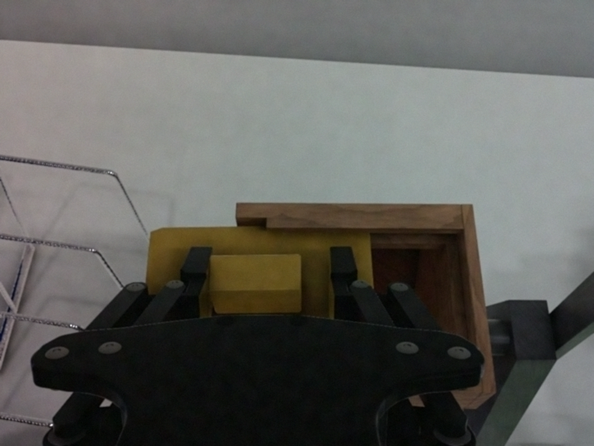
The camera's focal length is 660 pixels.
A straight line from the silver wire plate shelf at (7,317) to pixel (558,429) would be 269 mm long.
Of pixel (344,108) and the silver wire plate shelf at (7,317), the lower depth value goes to the silver wire plate shelf at (7,317).
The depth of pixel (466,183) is 401 mm.
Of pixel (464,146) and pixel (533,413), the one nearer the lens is pixel (533,413).
